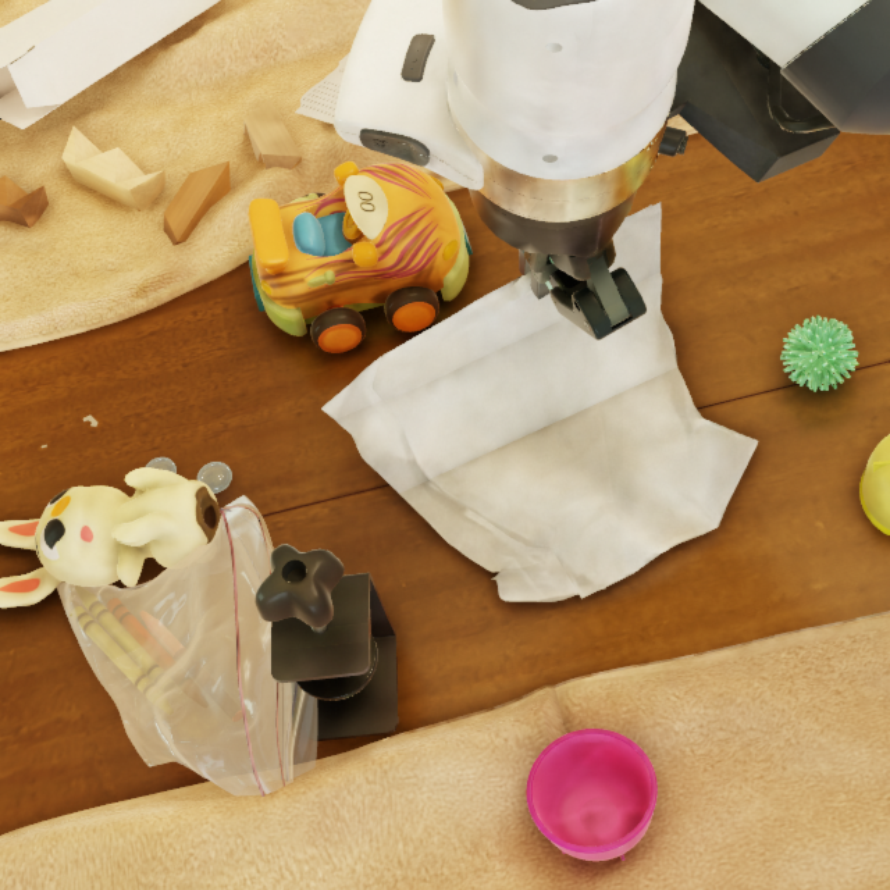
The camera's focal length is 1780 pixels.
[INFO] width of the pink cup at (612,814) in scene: 2.3 inches
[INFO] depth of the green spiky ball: 36.3 inches
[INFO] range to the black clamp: 33.1 inches
